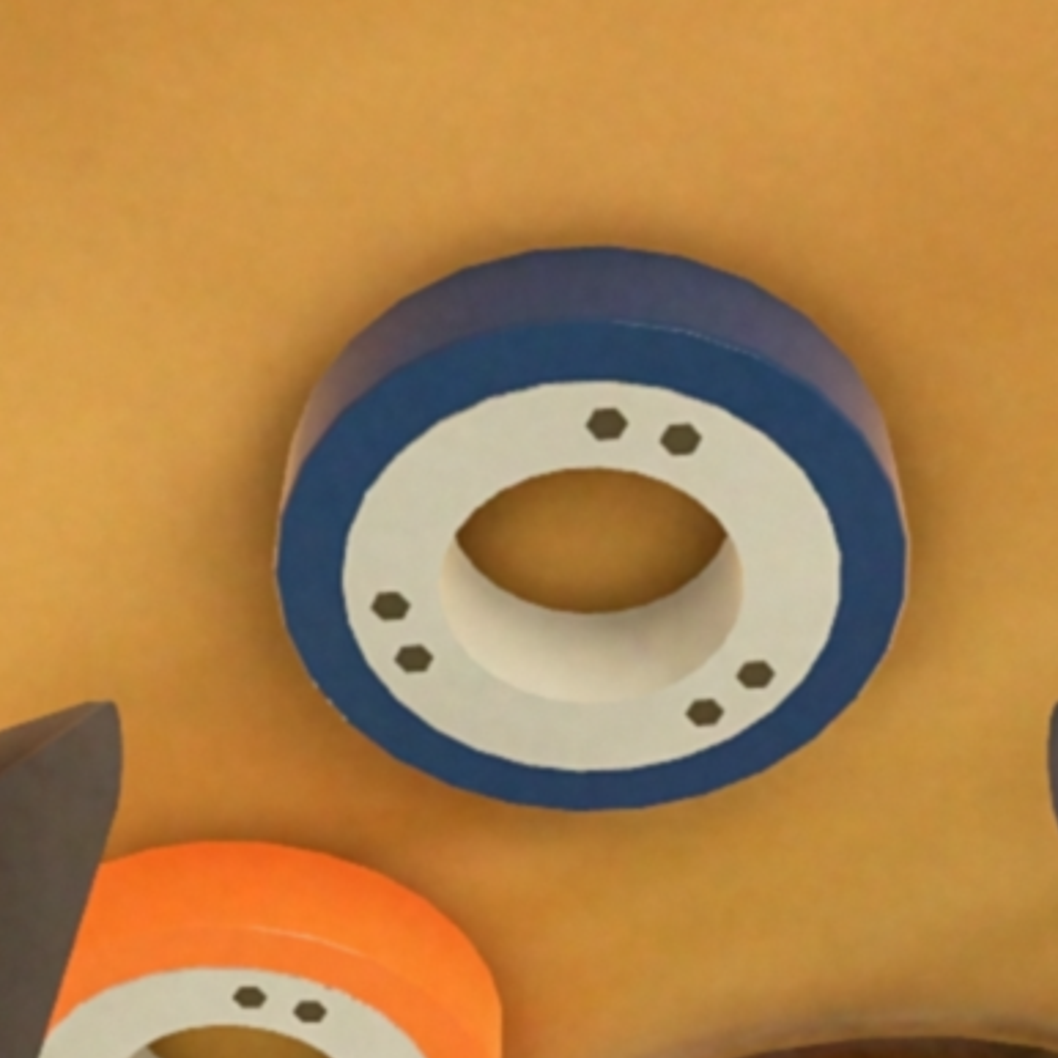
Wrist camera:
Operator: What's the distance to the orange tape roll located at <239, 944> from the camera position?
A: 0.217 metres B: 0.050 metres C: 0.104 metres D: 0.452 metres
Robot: A: 0.217 metres
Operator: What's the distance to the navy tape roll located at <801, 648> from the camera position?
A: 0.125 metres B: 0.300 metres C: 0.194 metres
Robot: C: 0.194 metres
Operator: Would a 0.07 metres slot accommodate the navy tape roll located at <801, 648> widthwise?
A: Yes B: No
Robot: A: Yes
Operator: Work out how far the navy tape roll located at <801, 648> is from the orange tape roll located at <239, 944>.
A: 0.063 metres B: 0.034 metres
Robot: A: 0.063 metres
